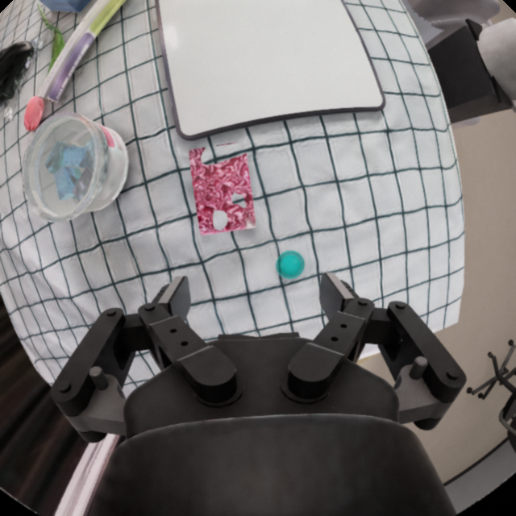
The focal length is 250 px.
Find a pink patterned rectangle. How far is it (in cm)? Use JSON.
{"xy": [235, 179], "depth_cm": 22.8}
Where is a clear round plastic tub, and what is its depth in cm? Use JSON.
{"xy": [111, 180], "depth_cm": 19.4}
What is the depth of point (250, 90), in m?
0.20
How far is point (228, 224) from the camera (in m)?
0.24
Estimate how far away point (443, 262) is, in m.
0.26
